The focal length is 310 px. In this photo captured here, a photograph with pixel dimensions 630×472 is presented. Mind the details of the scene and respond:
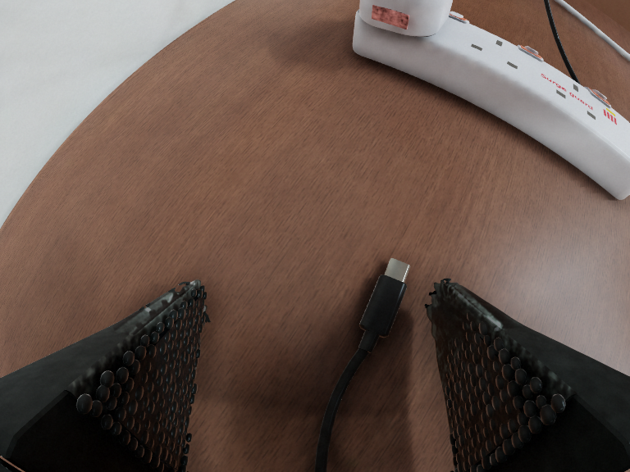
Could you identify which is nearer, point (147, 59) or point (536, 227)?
point (536, 227)

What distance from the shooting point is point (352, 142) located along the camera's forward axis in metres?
0.144

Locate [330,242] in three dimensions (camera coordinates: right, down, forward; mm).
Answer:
(6, 2, 125)

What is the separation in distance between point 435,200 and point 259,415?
0.113 m

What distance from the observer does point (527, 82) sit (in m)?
0.124

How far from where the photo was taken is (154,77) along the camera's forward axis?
0.176 meters

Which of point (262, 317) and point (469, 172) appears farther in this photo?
point (469, 172)

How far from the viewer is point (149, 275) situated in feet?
0.398

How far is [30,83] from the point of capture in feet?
0.380

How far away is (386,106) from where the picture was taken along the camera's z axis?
15.3 cm

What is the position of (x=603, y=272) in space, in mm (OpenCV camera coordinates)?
(148, 19, 112)

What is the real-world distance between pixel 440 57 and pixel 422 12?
2.9 cm

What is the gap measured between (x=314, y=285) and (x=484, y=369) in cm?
7.0

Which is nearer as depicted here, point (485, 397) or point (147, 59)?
point (485, 397)

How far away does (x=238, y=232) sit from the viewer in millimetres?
128

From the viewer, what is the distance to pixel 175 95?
16.6 cm

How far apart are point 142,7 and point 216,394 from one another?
23.7 centimetres
